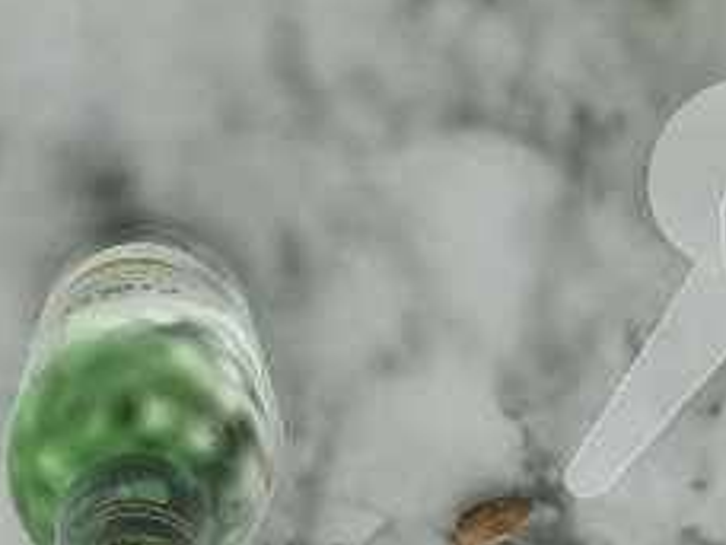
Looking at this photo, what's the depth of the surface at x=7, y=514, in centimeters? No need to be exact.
35
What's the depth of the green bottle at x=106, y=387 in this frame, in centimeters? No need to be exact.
24
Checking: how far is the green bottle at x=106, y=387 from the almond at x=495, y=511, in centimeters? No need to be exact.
15
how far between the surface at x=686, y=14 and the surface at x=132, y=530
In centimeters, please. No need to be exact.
20
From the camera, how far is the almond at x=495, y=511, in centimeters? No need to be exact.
36
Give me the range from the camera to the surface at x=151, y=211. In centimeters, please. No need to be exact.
34
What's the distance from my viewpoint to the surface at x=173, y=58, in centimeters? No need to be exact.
33
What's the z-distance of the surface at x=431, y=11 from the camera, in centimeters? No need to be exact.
34
